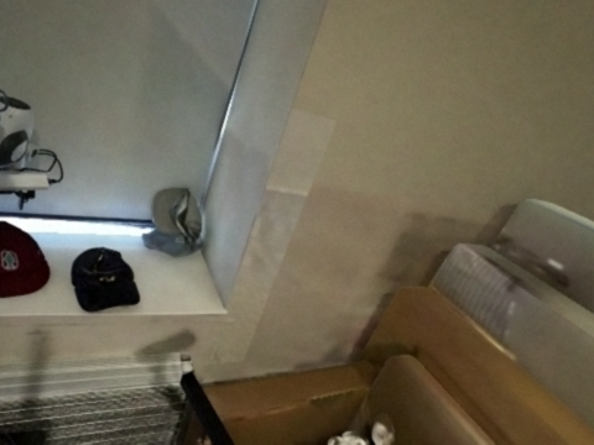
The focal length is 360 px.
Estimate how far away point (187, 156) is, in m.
1.333
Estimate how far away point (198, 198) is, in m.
1.446
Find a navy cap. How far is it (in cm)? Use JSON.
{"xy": [108, 273], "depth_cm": 106.7}
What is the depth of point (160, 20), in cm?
107.9
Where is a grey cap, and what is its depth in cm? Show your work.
Location: (180, 202)
Opposite edges: (152, 220), (201, 220)
Size in pixels = 201 - 152 = 49 px
Real size ≈ 19.1 cm
Depth = focal length · real size / size in pixels = 360 · 19.1 / 49 = 140.3 cm
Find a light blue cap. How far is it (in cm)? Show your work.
Location: (165, 246)
Opposite edges: (142, 239), (200, 249)
Size in pixels = √((200 - 142)² + (249 - 239)²) = 59 px
Real size ≈ 20.9 cm
Depth = focal length · real size / size in pixels = 360 · 20.9 / 59 = 127.5 cm
